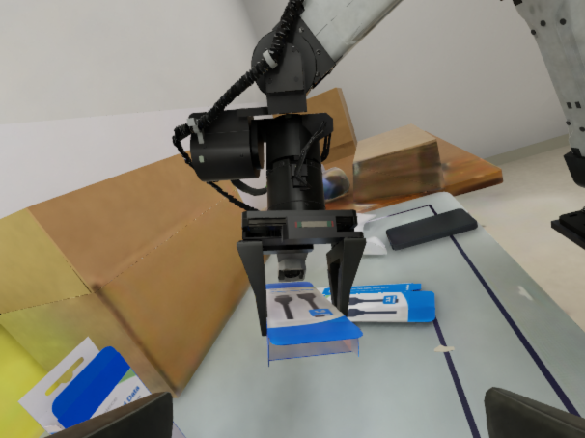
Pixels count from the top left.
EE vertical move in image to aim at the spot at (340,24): Up
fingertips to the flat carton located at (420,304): 37.0cm
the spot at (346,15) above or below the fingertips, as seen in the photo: Above
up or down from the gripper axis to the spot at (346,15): Up
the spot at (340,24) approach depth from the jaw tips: 16.5cm
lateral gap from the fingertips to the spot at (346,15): Right 2.6cm
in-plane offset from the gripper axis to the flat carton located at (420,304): Right 15.6cm, down 9.3cm
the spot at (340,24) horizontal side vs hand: Right
